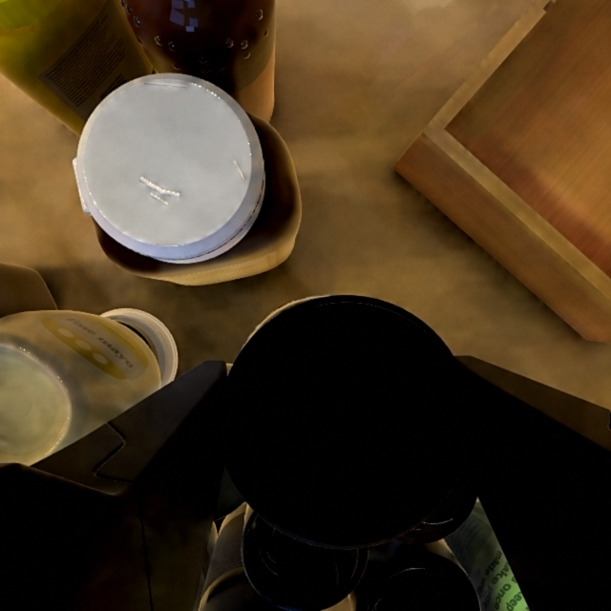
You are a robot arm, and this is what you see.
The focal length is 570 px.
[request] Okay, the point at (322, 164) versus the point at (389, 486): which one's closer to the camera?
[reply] the point at (389, 486)
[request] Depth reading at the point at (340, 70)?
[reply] 0.311 m
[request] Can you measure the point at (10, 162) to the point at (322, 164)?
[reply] 0.165 m
